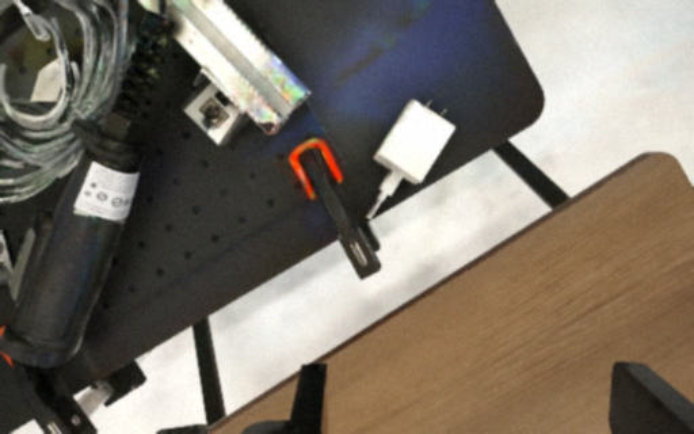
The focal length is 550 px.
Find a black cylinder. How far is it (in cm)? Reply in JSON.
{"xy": [56, 238], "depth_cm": 36.3}
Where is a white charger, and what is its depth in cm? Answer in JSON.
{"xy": [430, 130], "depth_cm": 39.2}
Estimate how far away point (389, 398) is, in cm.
45.6
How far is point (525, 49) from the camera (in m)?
1.101
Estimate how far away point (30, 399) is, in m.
0.403
